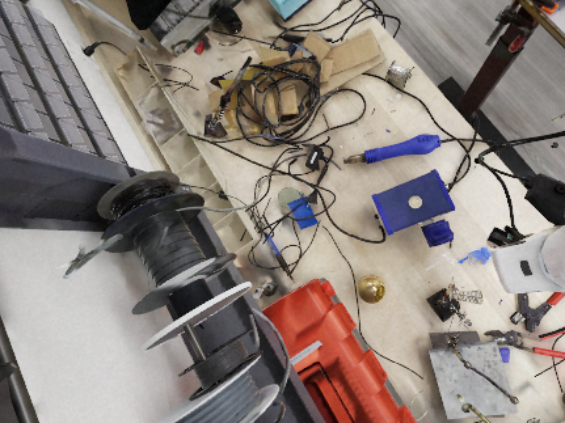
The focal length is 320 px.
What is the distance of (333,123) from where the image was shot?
0.910 m

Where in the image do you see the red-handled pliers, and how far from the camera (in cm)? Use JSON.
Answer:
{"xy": [534, 314], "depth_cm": 74.2}

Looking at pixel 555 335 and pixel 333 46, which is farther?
pixel 333 46

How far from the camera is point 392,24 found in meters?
1.819

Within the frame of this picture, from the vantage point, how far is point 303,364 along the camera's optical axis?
0.662m

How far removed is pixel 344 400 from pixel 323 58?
820 millimetres

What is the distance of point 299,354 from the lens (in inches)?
26.13

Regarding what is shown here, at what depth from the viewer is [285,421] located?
59.3 cm

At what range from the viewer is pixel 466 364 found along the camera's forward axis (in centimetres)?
65.9

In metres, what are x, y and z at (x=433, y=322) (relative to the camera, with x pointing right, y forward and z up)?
(0.371, 0.802, -0.273)

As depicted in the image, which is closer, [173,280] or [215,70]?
[173,280]

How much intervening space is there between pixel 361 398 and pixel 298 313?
7.69 inches

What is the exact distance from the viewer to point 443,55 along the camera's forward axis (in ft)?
5.683

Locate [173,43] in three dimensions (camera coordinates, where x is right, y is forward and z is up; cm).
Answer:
(-33.9, 100.0, 52.6)

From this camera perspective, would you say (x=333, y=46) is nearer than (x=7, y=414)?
No

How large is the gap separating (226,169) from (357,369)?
2.110 ft

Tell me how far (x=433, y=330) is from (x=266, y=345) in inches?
17.45

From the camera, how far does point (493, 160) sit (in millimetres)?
796
